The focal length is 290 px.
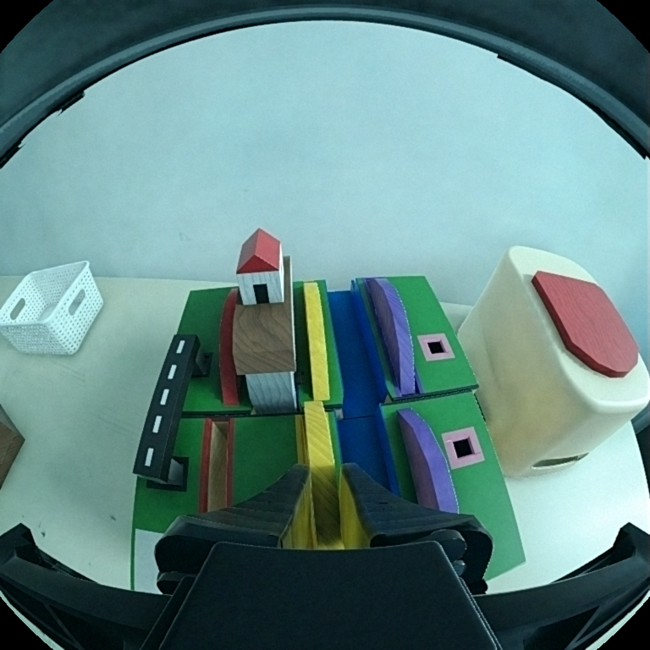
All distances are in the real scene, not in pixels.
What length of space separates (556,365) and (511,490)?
161 millimetres

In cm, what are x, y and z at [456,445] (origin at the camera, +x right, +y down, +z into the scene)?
(8.7, 8.0, 16.9)

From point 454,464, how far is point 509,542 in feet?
0.209

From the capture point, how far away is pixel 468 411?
172 mm

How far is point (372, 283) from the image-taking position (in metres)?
0.239

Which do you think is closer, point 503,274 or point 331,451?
point 331,451

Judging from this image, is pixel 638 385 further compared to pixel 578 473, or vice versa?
pixel 578 473

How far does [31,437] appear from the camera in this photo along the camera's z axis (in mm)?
245

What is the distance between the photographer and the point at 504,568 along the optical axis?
100 millimetres

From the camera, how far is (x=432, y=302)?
243mm

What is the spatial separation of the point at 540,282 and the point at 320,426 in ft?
0.827

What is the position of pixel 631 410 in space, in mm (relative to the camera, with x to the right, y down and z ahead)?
(267, 75, 144)

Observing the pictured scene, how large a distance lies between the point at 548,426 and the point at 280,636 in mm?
272

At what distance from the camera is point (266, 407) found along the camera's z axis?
0.174m

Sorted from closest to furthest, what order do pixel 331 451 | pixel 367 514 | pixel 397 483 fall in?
pixel 367 514, pixel 331 451, pixel 397 483

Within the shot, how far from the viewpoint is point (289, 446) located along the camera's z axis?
158mm

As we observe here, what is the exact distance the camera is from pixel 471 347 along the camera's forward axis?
33.4cm
